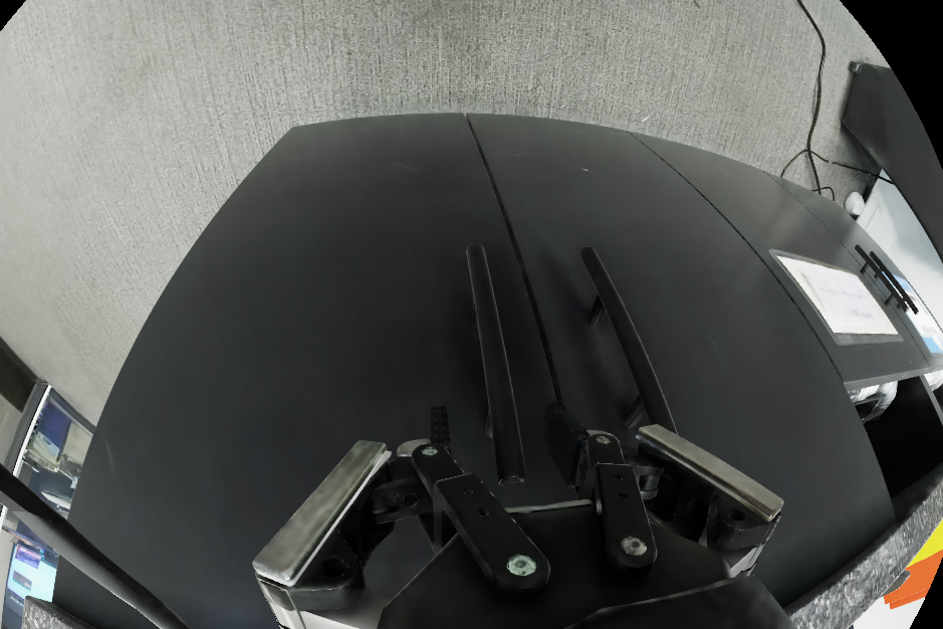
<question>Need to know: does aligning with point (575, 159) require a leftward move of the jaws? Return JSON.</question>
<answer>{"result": false}</answer>
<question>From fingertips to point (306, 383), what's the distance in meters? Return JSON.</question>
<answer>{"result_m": 0.112}</answer>
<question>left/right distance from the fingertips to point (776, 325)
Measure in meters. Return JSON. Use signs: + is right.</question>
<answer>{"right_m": 0.286}</answer>
